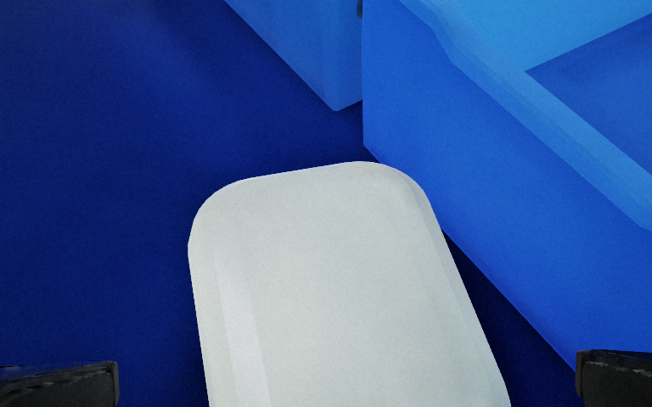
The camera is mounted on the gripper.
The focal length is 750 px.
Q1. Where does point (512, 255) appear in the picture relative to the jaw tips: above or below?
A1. above

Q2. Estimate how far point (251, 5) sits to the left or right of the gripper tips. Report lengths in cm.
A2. left 1.9

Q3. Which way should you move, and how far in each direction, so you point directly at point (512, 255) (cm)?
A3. right 2.8 and up 0.4

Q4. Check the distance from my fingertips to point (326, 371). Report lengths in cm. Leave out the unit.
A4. 0.8

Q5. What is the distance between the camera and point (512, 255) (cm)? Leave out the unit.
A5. 12.1

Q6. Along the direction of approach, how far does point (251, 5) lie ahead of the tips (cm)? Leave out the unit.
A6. 9.3

